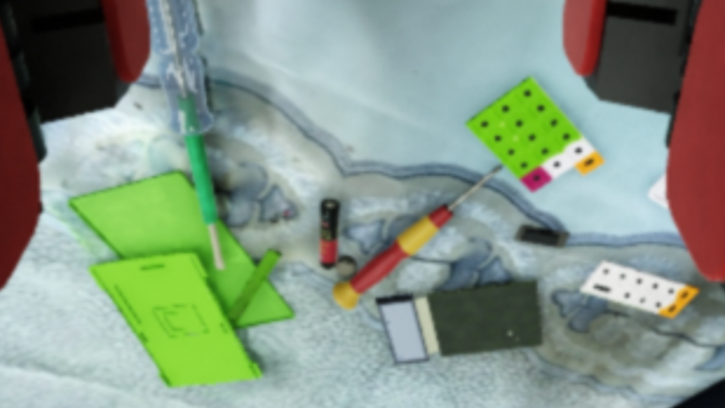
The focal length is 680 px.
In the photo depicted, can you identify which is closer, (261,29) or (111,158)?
(261,29)

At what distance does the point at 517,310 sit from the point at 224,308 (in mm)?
173

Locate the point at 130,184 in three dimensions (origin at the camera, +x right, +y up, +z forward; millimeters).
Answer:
(-118, 11, 347)

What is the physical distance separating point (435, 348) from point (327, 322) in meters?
0.070

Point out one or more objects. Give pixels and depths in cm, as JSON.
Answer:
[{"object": "clear blue green screwdriver", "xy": [179, 12], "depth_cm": 27.3}, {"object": "green perforated rectangle", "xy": [540, 141], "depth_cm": 32.9}, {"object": "green cover", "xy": [165, 282], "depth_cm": 38.7}, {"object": "dark green circuit board", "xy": [519, 324], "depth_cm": 41.0}]

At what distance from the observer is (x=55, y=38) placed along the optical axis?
0.127 m

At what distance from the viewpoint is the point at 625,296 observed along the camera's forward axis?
39.8 centimetres

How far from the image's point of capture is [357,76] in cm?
31.1

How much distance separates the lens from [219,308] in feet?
1.306

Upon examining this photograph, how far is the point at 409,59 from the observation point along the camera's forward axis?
0.306 meters

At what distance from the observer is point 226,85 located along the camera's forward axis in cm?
31.5

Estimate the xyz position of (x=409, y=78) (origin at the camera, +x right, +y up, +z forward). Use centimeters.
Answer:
(2.2, 5.9, 31.2)

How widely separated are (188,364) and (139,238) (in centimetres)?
10.6

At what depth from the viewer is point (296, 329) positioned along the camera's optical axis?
0.421m

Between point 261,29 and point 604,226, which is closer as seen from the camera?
point 261,29

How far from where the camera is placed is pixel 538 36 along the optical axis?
11.75 inches

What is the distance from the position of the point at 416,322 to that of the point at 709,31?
0.340 metres
